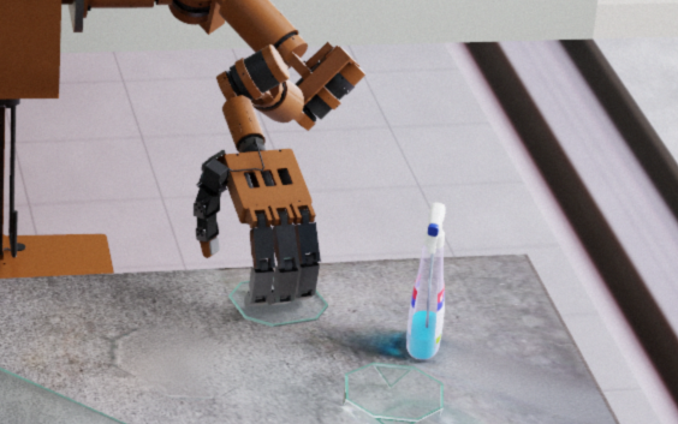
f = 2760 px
(1) How far does the camera sit from the surface at [207, 375]? Report lengths in feet.
Solution: 14.0
(2) I'd like to know the distance between the spray bottle at [424, 288] and the clear octagonal glass stand at [409, 388]. Report lengths in feet.
Solution: 0.6
(3) Checking: how far is the surface at [599, 389] from the surface at [232, 222]? Report lengths in feet.
Solution: 7.0
